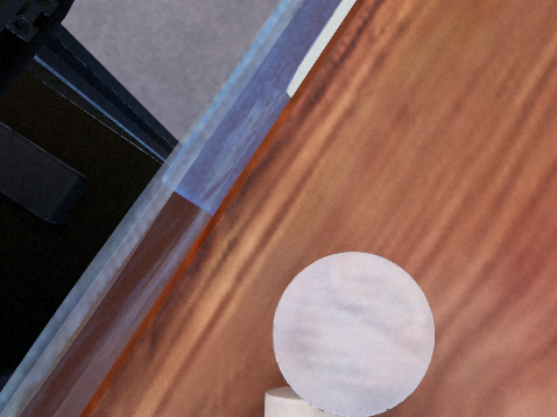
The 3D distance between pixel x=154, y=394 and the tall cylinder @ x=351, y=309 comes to 4.3 inches.
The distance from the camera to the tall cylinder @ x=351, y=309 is 4.8 inches.
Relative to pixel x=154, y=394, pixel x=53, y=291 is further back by 21.2 inches.
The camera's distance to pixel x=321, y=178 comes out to 8.5 inches.
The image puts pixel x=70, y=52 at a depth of 14.3 inches.
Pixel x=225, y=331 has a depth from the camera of 8.3 inches.
